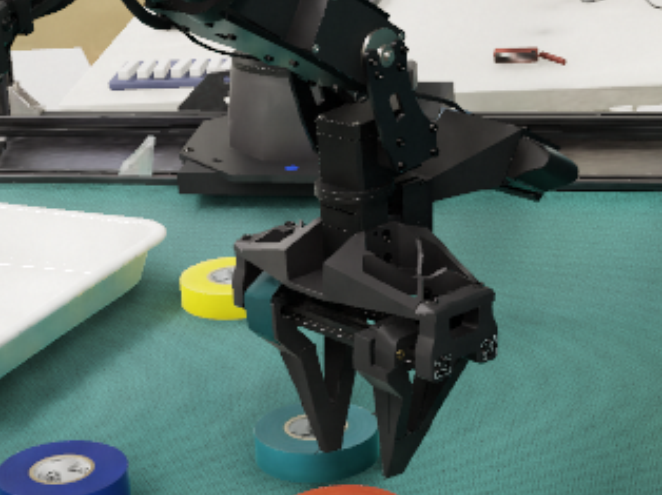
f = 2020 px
Is the camera more than 1.9 m away from the blue tape seen at (85, 470)?
No.
distance from camera to the spot at pixel (213, 152) (m)? Roughly is fine. Leave out the unit.
1.6
How far from the camera would you say the spot at pixel (587, 258) is (m)? Roughly is fine. Leave out the unit.
1.5
What is the depth value of the spot at pixel (108, 131) (m)? Roughly is fine. Leave out the unit.
1.8
Is the spot at pixel (616, 192) further away from the camera than the spot at pixel (161, 64)?
No.
From where this photo was taken, how far away is the spot at pixel (530, 470) (m)? Roughly is fine. Leave out the unit.
1.1
